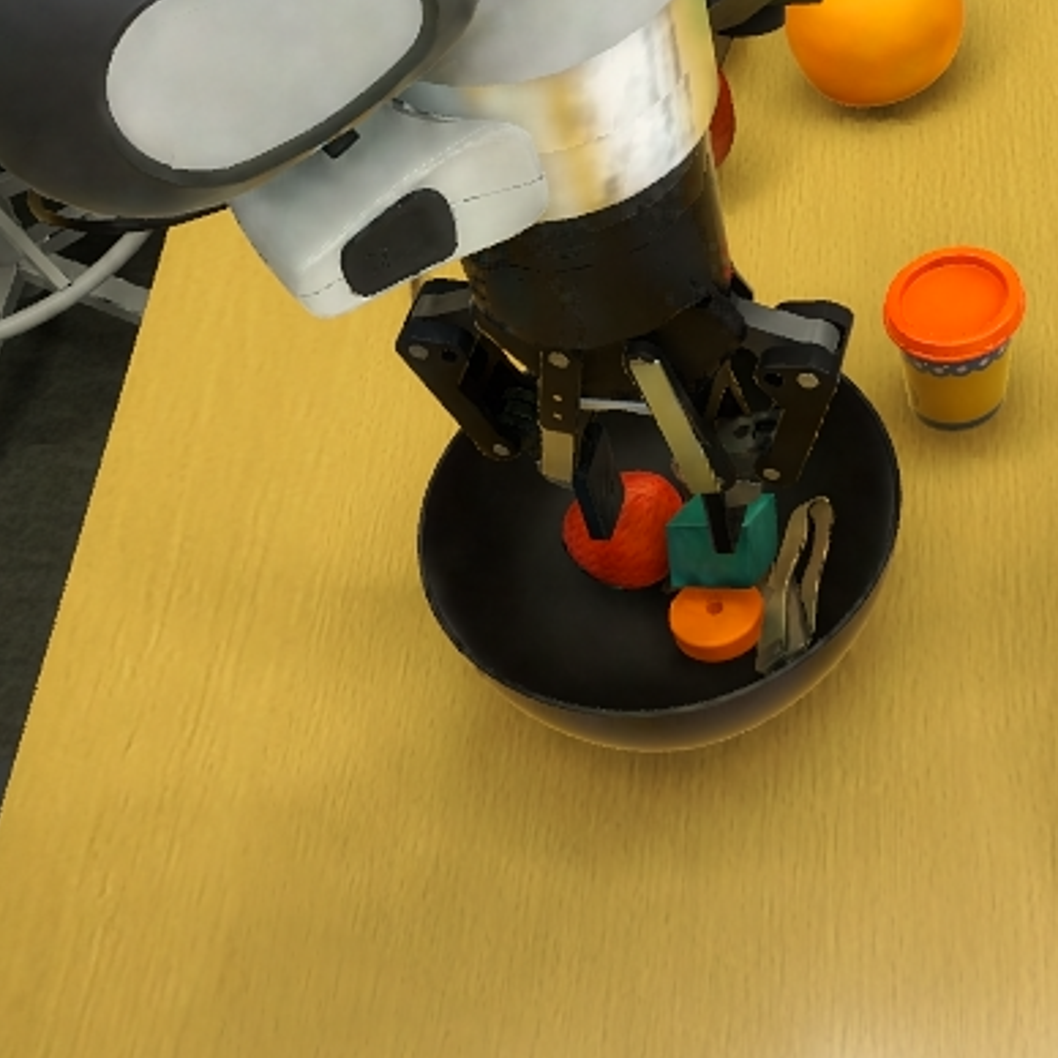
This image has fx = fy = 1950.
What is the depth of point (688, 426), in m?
0.579
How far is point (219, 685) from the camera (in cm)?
75.7
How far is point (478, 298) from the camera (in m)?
0.543
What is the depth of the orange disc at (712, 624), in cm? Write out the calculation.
True size: about 3.3 cm
Edges: (670, 624), (760, 624)
Size in the image = 760 - 670 = 90 px
Distance = focal length * true size / size in the image = 1950 * 3.3 / 90 = 71.5 cm
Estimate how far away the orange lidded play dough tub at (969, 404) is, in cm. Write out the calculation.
True size: about 3.6 cm
Edges: (908, 391), (1005, 382)
Size in the image = sqrt((1005 - 908)^2 + (391 - 382)^2) = 97 px
Distance = focal length * true size / size in the image = 1950 * 3.6 / 97 = 72.4 cm
